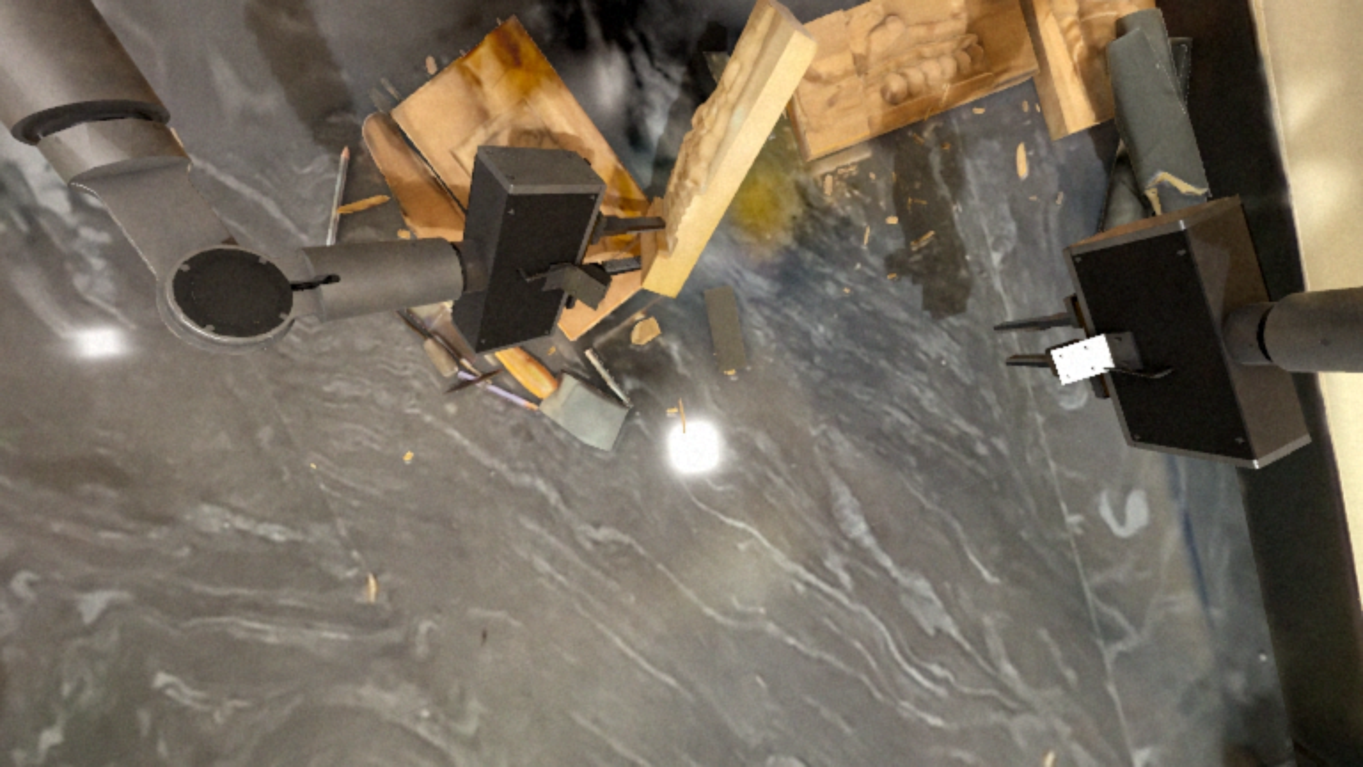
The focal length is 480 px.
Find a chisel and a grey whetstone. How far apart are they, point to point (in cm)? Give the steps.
Chisel: pixel (526, 364), depth ≈ 56.8 cm
Grey whetstone: pixel (597, 411), depth ≈ 59.8 cm
Gap in the image plane ≈ 9.7 cm
Depth gap = 59.8 - 56.8 = 3.0 cm
Distance = √(gap in the image plane² + depth gap²) = √(9.7² + 3.0²) = 10.2 cm
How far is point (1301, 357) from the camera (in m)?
0.253
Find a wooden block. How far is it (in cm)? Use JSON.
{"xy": [423, 203], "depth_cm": 54.4}
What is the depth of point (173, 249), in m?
0.261
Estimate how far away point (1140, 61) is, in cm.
51.9
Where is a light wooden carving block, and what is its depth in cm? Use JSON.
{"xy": [783, 52], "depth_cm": 32.1}
